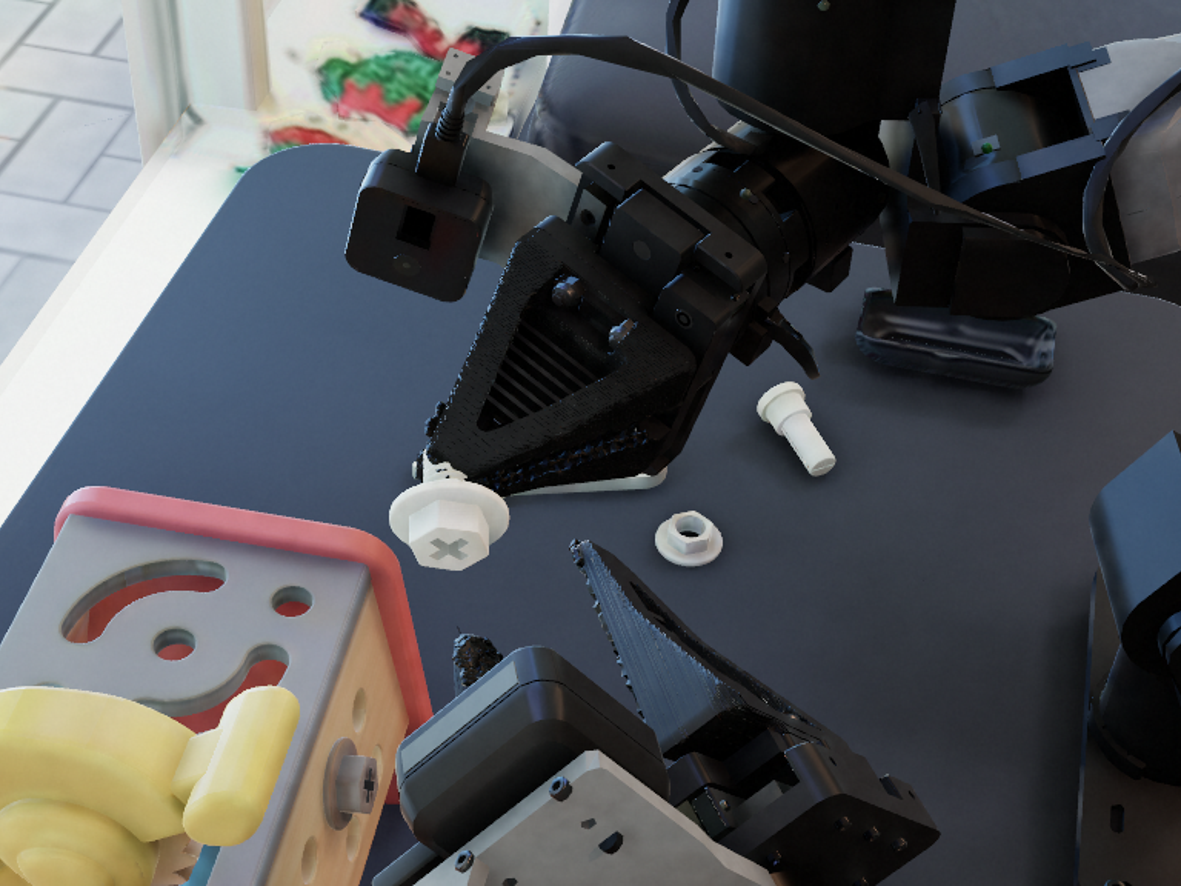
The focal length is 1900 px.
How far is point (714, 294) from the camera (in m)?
0.559
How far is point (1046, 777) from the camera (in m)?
0.859
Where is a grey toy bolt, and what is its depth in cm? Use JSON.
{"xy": [359, 792], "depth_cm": 69.2}
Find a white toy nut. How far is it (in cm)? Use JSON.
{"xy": [674, 545], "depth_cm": 95.2}
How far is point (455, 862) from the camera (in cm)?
35.6
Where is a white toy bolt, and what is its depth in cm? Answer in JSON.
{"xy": [426, 519], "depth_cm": 52.9}
